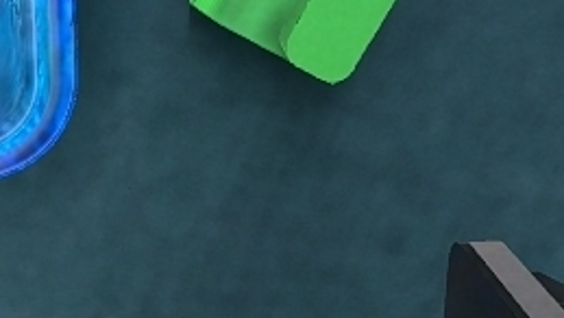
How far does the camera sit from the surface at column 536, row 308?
13 cm.

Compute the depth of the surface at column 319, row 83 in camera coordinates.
40 cm.

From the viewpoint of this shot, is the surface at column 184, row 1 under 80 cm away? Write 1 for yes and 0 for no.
1

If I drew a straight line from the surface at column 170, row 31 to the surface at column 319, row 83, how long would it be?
7 cm.

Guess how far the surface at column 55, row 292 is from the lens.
42 cm.

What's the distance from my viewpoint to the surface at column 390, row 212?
43 cm.

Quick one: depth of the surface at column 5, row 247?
41 cm.

